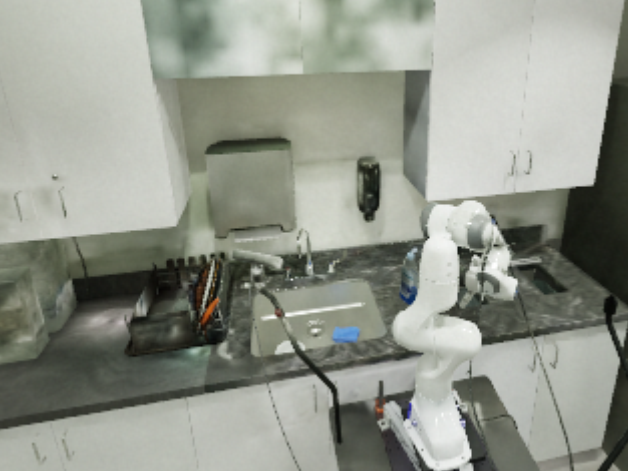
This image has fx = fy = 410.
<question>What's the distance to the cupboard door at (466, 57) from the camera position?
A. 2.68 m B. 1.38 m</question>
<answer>B.</answer>
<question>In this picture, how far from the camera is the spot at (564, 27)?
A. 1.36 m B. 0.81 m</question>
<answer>A.</answer>
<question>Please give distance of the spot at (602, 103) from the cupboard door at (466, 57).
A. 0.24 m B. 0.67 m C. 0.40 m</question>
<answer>B.</answer>
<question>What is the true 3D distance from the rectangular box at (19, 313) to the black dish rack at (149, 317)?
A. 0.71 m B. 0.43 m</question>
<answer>B.</answer>
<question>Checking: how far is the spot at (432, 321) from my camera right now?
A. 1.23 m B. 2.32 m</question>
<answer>A.</answer>
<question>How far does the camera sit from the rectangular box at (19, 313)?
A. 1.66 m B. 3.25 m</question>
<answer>A.</answer>
